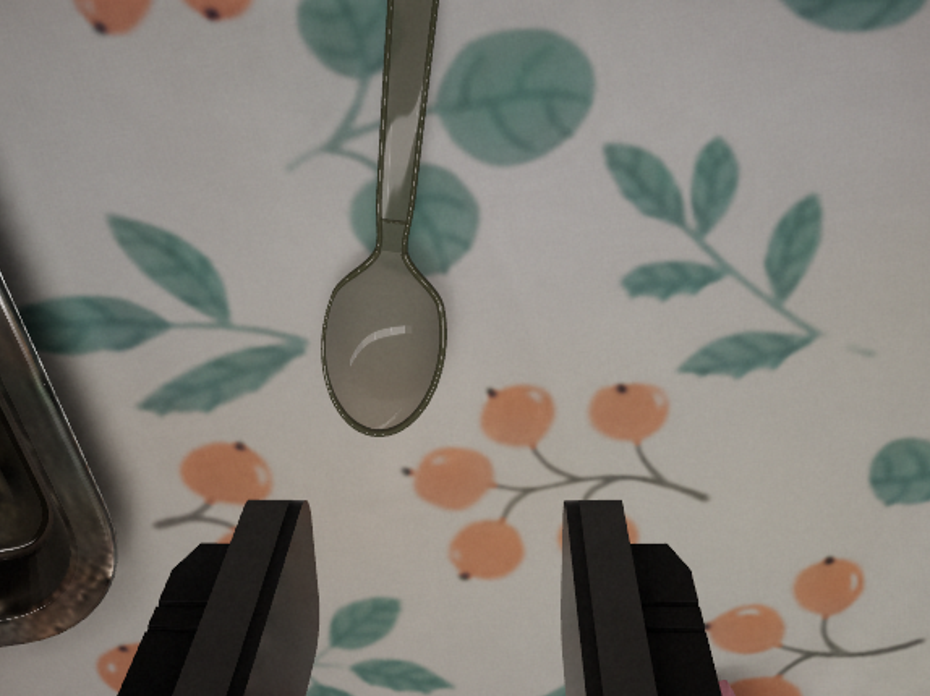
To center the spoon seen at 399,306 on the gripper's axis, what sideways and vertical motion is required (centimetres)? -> Go 1.9cm left and 3.9cm down.
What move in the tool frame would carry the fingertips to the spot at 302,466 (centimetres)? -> It's 4.8cm left, 8.9cm down and 16.5cm forward in the gripper's frame.
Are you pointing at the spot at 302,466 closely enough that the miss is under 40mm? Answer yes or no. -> no
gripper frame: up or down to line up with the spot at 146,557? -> Go down.
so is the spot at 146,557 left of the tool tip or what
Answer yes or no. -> yes
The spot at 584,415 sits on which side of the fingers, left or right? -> Easy: right.
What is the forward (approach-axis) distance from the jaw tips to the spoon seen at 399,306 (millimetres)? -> 161mm more.
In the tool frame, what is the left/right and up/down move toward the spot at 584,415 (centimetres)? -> The gripper should go 2.8cm right and 7.2cm down.
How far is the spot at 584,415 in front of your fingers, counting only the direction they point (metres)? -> The spot at 584,415: 0.163m.
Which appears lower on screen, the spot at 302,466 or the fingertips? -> In the image, the fingertips appear lower than the spot at 302,466.
